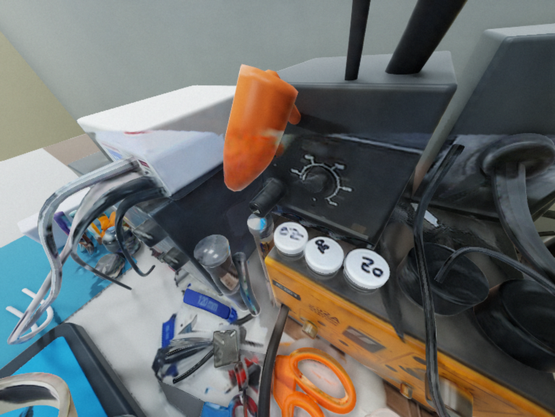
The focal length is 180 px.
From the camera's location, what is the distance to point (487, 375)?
0.098m

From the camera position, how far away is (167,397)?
7.32 inches

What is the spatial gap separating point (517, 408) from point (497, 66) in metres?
0.195

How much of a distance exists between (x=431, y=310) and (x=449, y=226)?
120mm

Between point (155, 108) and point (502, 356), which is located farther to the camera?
point (155, 108)

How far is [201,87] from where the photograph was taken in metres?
0.208

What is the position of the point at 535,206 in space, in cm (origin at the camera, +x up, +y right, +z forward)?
(0.1, 20.8, 14.3)

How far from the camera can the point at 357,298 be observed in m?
0.131

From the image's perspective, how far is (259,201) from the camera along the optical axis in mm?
141

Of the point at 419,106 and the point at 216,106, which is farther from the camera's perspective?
the point at 216,106

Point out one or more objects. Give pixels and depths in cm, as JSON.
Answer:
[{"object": "clear cylinder", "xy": [217, 253], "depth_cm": 14.0}, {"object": "jar", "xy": [318, 249], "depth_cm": 13.9}, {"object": "white box", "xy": [190, 127], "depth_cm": 13.9}, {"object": "orange plastic handle", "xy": [248, 118], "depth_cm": 4.9}]

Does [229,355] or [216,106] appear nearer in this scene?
[216,106]

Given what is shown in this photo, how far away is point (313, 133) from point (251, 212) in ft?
0.549

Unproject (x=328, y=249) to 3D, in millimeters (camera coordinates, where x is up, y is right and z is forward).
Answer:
(-32, 40, 139)

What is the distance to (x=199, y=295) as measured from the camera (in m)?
0.257

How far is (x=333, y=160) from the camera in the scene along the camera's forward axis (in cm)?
12.0

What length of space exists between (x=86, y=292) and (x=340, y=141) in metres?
0.419

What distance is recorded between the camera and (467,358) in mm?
103
